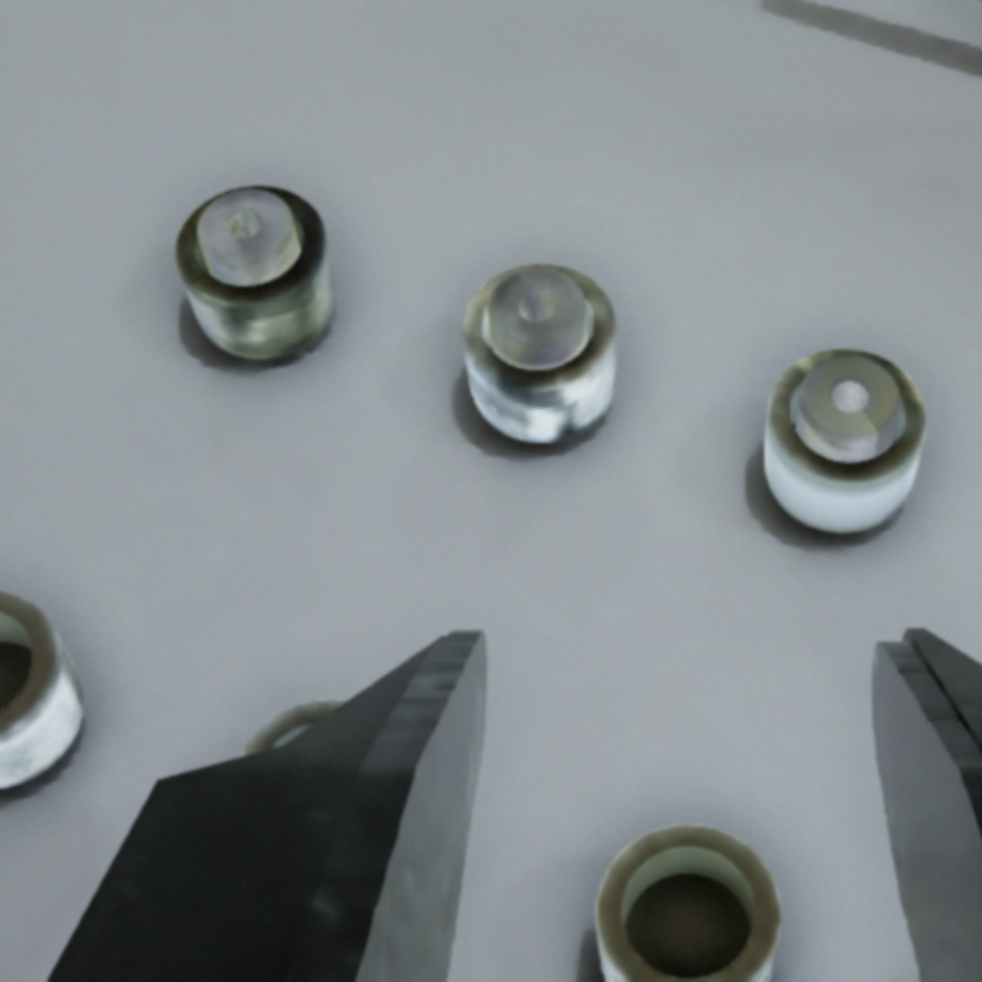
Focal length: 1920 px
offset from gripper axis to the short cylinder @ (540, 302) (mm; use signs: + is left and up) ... [13, 12]
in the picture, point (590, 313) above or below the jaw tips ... above
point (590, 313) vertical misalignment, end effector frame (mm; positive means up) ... 10
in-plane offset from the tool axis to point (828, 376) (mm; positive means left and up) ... [-14, 7]
